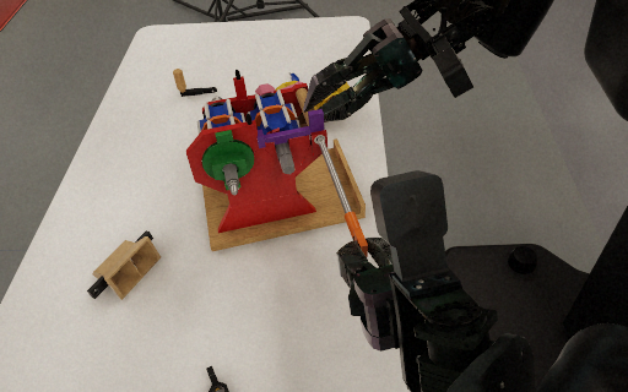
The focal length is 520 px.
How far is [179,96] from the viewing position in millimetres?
1124

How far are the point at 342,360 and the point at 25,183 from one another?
193.2 centimetres

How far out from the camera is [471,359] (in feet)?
1.073

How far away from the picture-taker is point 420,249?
380 mm

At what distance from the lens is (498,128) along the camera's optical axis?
7.156 feet

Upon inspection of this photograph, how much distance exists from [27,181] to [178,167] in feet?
4.954

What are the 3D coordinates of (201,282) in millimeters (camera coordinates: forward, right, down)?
(782, -169, 130)

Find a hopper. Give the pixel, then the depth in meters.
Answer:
(130, 266), 0.776 meters

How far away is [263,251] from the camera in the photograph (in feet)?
2.677

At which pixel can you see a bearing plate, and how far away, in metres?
[227, 150], 0.711 metres

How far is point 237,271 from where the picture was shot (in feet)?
2.600

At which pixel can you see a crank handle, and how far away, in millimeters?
(185, 93), 1117 millimeters

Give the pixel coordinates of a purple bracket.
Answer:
(319, 116)

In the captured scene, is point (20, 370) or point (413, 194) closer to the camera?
point (413, 194)

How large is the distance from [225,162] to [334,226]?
0.747 ft

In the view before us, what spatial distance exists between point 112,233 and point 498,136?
5.624 feet

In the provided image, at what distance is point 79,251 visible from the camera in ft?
2.746

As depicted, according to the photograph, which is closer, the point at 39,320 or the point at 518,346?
the point at 518,346

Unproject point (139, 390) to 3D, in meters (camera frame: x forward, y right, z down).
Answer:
(0.670, -0.225, 0.250)

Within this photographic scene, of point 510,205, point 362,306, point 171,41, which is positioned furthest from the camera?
point 510,205

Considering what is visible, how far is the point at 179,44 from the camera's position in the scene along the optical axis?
1.278 m
